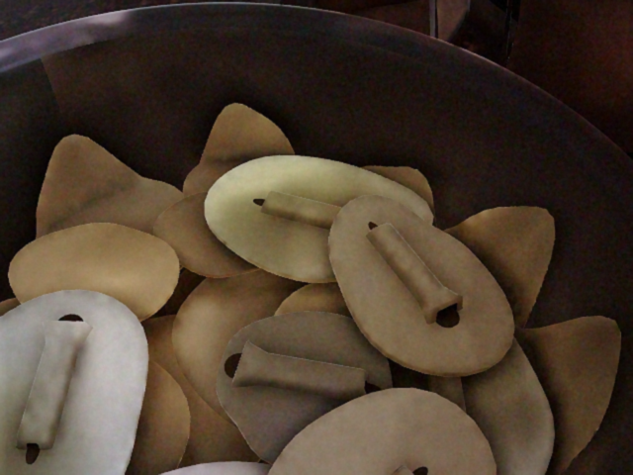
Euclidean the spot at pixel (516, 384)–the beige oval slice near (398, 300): 5 centimetres.
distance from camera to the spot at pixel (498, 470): 18 centimetres.
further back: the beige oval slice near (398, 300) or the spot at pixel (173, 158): The spot at pixel (173, 158).
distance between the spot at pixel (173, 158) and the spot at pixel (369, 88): 9 centimetres.
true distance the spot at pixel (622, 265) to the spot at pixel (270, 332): 11 centimetres.
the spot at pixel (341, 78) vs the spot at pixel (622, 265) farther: The spot at pixel (341, 78).
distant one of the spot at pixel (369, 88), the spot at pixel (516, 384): The spot at pixel (369, 88).
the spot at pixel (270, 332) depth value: 21 centimetres.
